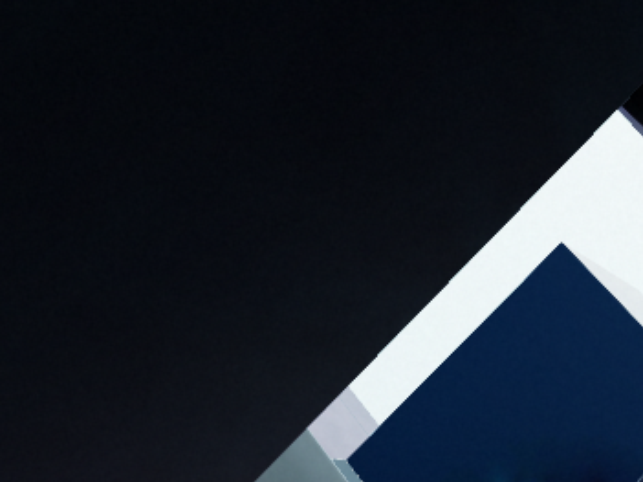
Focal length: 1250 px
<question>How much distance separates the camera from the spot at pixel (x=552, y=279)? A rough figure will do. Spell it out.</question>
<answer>One hundred seventy-three centimetres</answer>
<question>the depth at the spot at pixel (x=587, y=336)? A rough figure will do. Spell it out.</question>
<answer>One hundred sixty-nine centimetres</answer>
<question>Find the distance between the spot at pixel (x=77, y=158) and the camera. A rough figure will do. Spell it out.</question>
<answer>Eight centimetres</answer>
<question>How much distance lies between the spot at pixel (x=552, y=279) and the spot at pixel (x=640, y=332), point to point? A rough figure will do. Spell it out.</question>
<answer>Fifteen centimetres</answer>
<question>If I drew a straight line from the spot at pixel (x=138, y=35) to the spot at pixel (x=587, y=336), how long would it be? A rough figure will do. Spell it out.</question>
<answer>One hundred sixty-six centimetres</answer>
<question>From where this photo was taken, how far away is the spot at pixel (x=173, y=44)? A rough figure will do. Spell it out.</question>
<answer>Eight centimetres</answer>
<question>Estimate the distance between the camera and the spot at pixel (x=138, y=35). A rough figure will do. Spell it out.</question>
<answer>Eight centimetres</answer>
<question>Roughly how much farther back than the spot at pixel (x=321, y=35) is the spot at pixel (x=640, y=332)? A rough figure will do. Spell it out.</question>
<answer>One hundred fifty-seven centimetres</answer>
